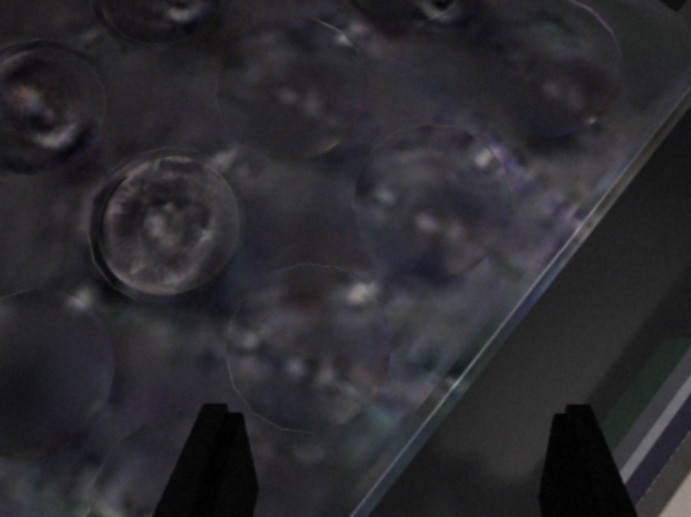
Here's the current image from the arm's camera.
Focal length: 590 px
* **the grey round cap est. width (cm):** 4.5
* **sensor-to-grey round cap distance (cm):** 18.5
